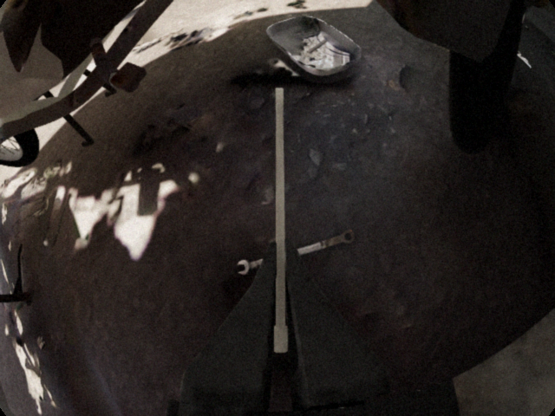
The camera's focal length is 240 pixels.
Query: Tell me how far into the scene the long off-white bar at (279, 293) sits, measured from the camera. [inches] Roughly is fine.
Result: Somewhere near 4 inches.
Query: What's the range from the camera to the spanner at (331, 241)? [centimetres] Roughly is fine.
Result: About 29 centimetres.
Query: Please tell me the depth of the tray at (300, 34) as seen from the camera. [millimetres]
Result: 435 millimetres or so.
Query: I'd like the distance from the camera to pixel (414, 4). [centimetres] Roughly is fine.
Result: Close to 7 centimetres.
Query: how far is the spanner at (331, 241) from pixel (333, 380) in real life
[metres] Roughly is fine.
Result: Straight line: 0.26 metres.
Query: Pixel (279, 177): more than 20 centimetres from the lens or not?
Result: No
